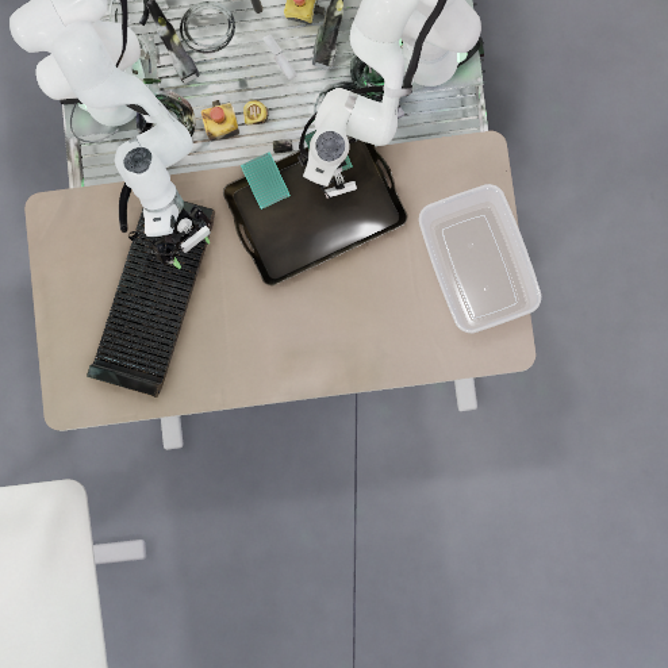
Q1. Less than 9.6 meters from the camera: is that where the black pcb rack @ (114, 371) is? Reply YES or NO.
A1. YES.

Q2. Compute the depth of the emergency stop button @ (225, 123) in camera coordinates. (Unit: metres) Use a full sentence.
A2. The camera sees the emergency stop button @ (225, 123) at a depth of 4.67 meters.

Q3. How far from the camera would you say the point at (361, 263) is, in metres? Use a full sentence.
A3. From where the picture was taken, the point at (361, 263) is about 4.51 meters away.

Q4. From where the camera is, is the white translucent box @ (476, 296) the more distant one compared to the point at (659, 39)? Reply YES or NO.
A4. NO.

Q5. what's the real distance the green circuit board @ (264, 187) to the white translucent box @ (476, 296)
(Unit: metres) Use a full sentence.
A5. Going straight from the green circuit board @ (264, 187) to the white translucent box @ (476, 296) covers 0.59 meters.

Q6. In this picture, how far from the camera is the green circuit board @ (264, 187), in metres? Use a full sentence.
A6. The green circuit board @ (264, 187) appears at a camera distance of 4.54 meters.

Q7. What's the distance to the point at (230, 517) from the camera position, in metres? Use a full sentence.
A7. Seen from the camera, the point at (230, 517) lies at a depth of 5.34 meters.

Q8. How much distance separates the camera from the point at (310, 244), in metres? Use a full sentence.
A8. The distance between the lens and the point at (310, 244) is 4.53 meters.

